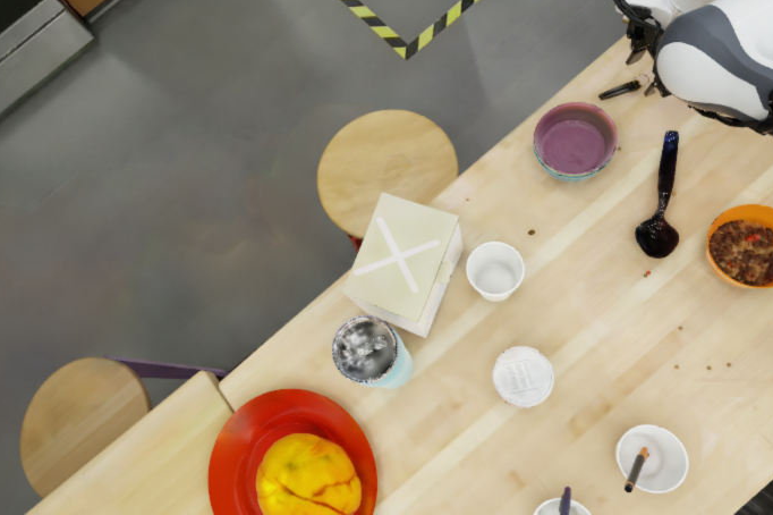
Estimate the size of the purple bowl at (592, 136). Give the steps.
Actual size ≈ 11.1 cm
Edge pixels: (575, 102), (575, 174)
Apparent size = 174 - 102 = 72 px
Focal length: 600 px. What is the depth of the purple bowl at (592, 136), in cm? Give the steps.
Depth = focal length × actual size / apparent size = 600 × 11.1 / 72 = 92.5 cm
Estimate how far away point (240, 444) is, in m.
0.927
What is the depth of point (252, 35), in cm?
243.4
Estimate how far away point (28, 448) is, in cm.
136.8
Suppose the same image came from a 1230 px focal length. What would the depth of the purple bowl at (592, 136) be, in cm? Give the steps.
Depth = focal length × actual size / apparent size = 1230 × 11.1 / 72 = 189.6 cm
